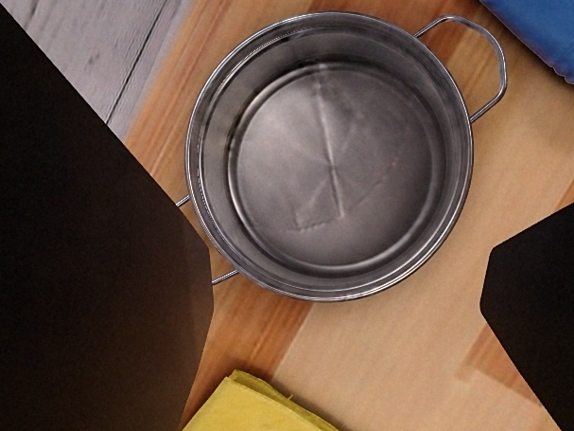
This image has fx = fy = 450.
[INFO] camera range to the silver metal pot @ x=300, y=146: 18cm
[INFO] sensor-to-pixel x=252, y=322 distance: 19cm
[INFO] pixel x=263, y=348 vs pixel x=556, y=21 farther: pixel x=263, y=348
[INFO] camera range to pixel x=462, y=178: 14cm
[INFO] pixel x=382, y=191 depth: 18cm
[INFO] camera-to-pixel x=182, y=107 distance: 20cm
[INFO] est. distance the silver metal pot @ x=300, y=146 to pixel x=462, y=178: 7cm
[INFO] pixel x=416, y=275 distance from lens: 17cm
